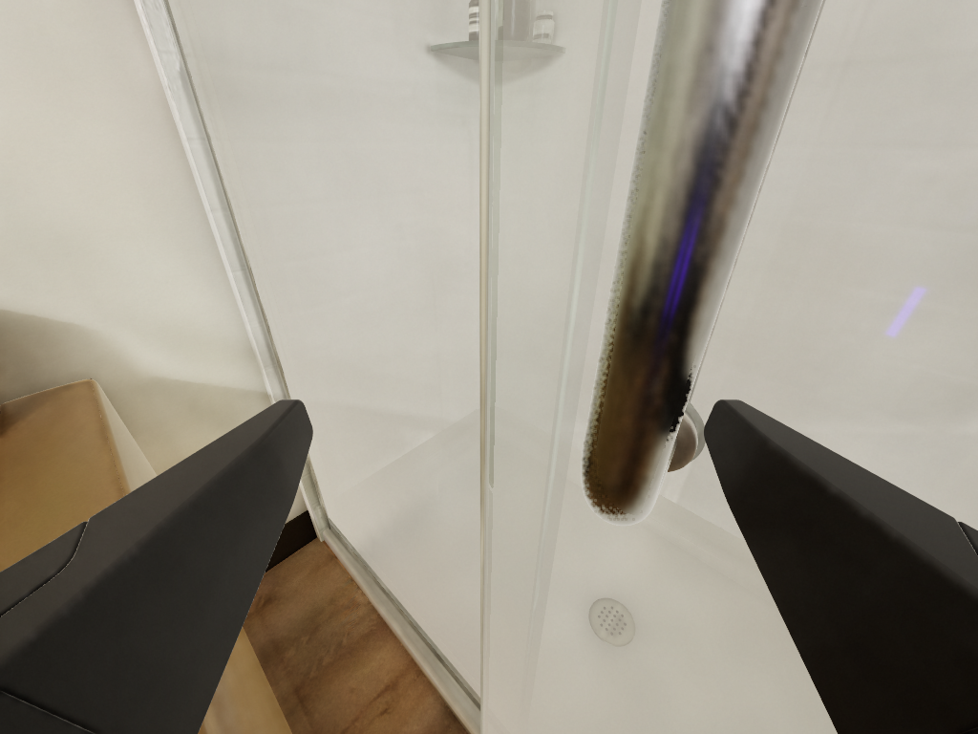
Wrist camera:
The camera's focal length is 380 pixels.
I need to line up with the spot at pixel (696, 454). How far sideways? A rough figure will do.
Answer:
right by 7 centimeters
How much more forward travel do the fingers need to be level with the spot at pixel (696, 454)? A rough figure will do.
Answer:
3 centimeters
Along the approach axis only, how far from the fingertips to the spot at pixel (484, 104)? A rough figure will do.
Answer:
9 centimeters
